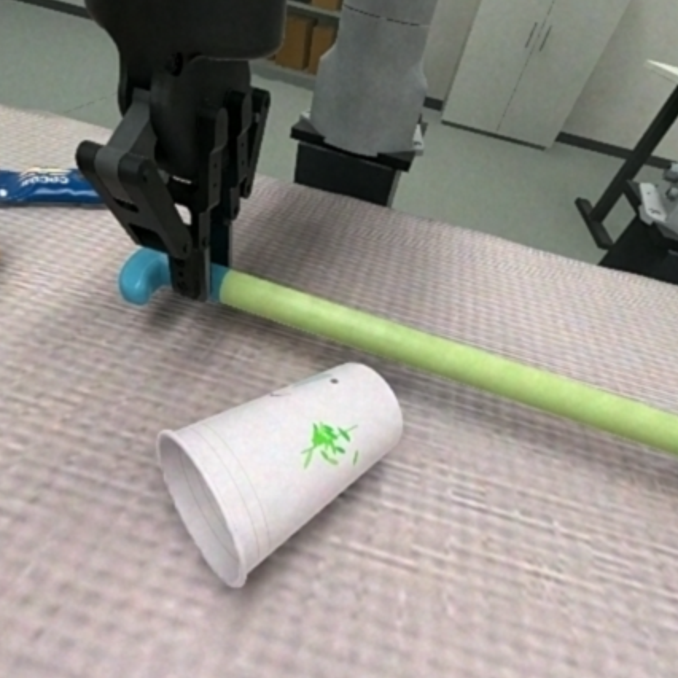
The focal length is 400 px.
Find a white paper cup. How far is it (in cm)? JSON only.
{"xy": [258, 505], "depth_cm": 14.3}
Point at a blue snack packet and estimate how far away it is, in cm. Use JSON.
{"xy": [37, 188], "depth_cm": 33.3}
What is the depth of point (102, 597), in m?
0.162
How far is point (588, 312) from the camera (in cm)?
37.3
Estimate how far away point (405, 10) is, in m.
0.444
